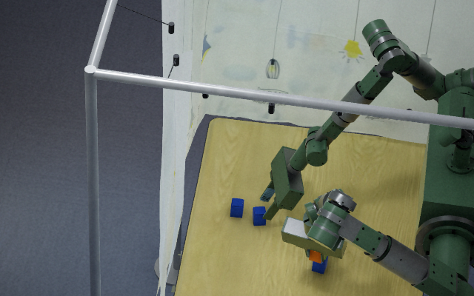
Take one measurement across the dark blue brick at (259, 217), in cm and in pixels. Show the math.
Real span ≈ 5.1 cm
Opposite edges: (259, 206), (259, 225)
Apparent span = 225 − 206 = 19 px
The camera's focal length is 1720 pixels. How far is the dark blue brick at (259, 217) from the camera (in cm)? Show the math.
Depth = focal length × real span / apparent span = 1720 × 5.1 / 19 = 461.7 cm
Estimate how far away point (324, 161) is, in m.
4.253
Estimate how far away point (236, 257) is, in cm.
443.6
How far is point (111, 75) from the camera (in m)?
3.157
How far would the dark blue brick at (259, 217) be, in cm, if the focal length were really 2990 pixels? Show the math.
Depth = focal length × real span / apparent span = 2990 × 5.1 / 19 = 802.6 cm
